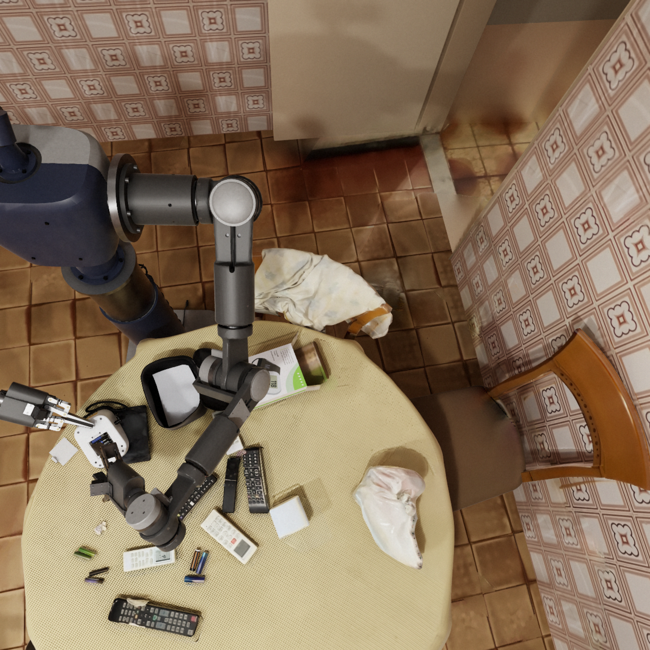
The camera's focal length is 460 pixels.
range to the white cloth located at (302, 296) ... 1.37m
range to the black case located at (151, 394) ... 1.29m
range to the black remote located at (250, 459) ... 1.24m
